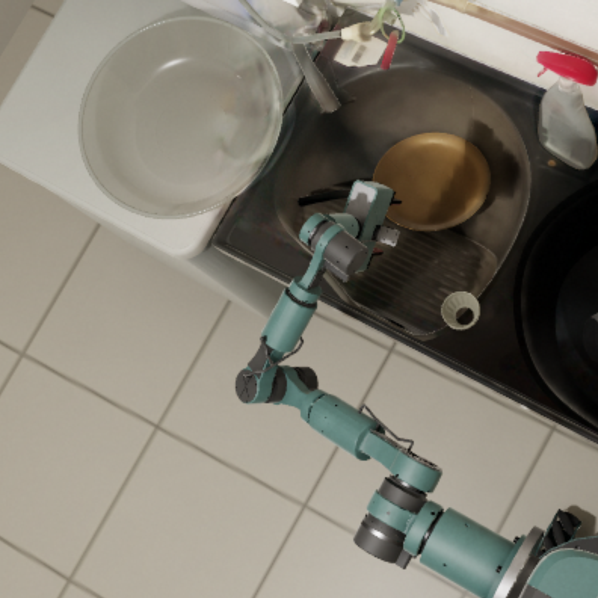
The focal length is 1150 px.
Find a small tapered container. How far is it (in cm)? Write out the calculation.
Pixel: (459, 296)
Edges: (441, 310), (480, 310)
Size in the image = 480 - 441 = 39 px
Real size: about 7.0 cm
Distance = focal length * real size / size in the image = 1150 * 7.0 / 39 = 206.4 cm
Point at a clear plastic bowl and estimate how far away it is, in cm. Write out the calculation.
Pixel: (198, 115)
Edges: (78, 117), (282, 117)
Size in the image = 282 - 78 = 204 px
Real size: about 41.7 cm
Distance = focal length * real size / size in the image = 1150 * 41.7 / 204 = 235.1 cm
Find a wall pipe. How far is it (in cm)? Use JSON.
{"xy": [480, 14], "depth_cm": 191.4}
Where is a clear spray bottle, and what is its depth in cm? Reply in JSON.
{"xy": [573, 126], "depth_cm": 197.2}
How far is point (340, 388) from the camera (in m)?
2.996
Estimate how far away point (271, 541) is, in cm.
294.6
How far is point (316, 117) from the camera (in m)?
2.268
